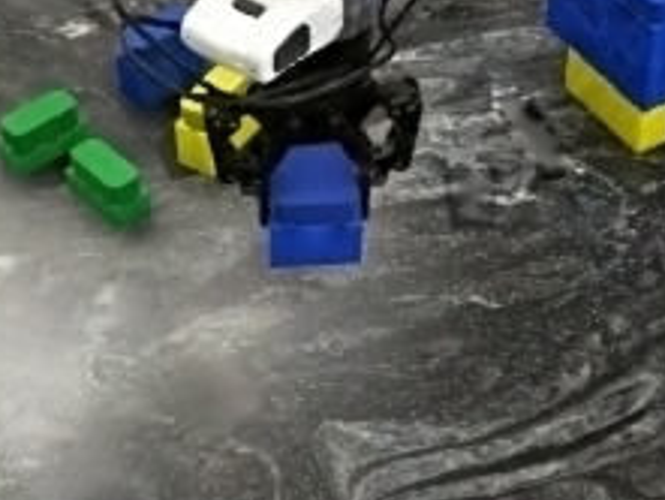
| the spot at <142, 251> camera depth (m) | 1.33 |
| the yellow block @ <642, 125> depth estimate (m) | 1.38 |
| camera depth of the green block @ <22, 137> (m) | 1.37 |
